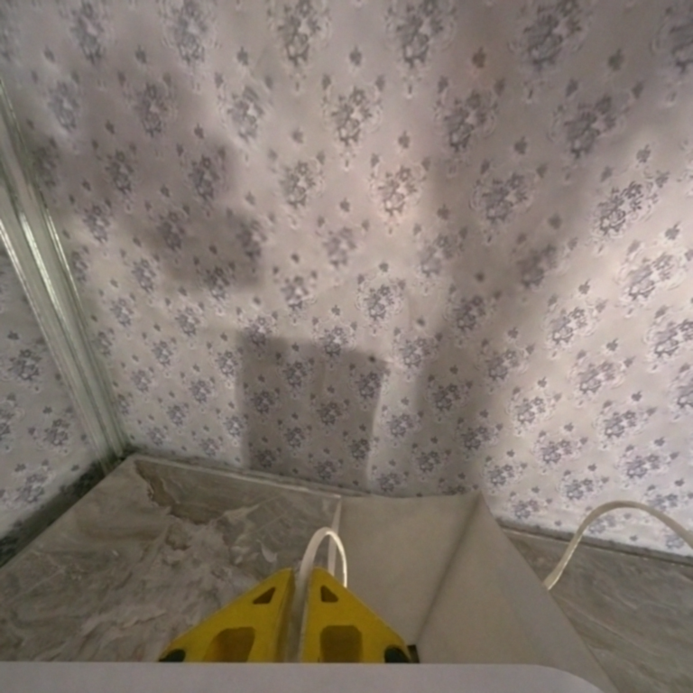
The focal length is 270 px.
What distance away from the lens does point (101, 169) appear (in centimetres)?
35.3

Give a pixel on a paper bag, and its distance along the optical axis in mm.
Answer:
[396, 569], 243 mm

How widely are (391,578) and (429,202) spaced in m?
0.382

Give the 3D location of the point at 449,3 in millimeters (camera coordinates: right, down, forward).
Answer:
(92, -306, 244)

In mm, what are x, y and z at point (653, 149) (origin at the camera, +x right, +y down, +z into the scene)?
(293, -188, 260)

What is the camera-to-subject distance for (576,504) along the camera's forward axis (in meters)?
0.443

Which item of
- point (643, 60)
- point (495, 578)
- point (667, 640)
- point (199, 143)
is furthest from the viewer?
point (667, 640)

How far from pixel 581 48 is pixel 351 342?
14.18 inches

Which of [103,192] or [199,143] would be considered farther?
[103,192]

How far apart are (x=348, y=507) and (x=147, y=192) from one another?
440 millimetres

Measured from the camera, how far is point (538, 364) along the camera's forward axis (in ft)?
1.186

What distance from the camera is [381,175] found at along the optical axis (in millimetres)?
305

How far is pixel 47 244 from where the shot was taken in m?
0.393

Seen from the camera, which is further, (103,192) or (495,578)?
(103,192)

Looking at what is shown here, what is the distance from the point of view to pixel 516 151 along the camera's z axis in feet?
0.910

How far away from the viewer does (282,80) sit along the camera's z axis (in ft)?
0.936

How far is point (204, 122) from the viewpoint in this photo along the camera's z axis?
1.024 feet

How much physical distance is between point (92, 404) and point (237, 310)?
352 millimetres
